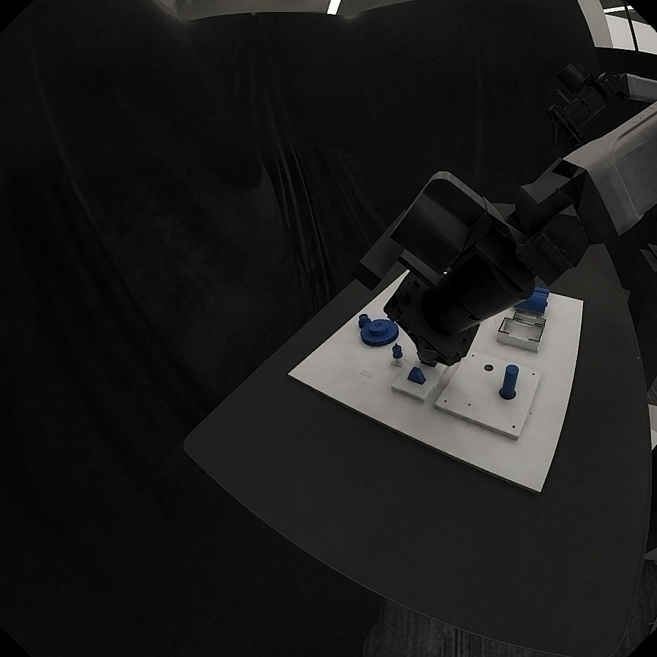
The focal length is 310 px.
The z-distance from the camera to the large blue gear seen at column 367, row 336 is 48 cm.
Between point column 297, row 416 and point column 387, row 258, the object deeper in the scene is point column 297, row 416.
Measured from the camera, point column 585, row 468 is 22 cm away.
